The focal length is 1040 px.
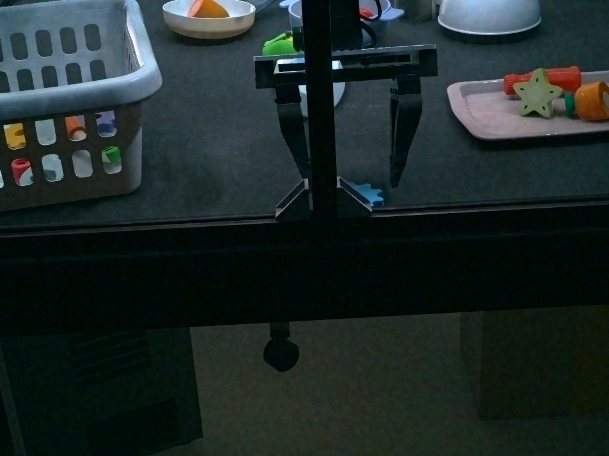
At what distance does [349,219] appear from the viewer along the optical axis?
82.3cm

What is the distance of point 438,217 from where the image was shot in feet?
2.701

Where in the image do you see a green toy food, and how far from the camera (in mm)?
(536, 88), 1010 mm

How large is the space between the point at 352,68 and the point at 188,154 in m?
0.204

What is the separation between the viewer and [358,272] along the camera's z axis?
871mm

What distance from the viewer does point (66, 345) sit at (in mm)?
1563

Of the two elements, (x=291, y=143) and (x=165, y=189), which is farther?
(x=165, y=189)

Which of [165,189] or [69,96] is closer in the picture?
[69,96]

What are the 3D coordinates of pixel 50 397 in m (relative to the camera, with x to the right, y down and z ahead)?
(-0.388, 0.260, 1.590)

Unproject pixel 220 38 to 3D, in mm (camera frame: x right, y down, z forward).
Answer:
(-103, -233, 1275)

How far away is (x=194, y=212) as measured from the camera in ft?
2.902

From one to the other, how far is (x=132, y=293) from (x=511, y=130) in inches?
15.42

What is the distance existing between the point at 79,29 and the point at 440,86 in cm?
38.4

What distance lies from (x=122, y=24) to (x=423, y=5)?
0.415 m

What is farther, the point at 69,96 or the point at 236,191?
the point at 236,191

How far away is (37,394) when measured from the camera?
1.577 meters

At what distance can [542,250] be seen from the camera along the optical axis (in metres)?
0.832

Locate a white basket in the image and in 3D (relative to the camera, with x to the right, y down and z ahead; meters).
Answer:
(127, 51), at (-0.173, -0.172, 1.016)

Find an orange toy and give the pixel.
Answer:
(589, 104)

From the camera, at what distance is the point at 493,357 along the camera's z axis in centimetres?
172.8
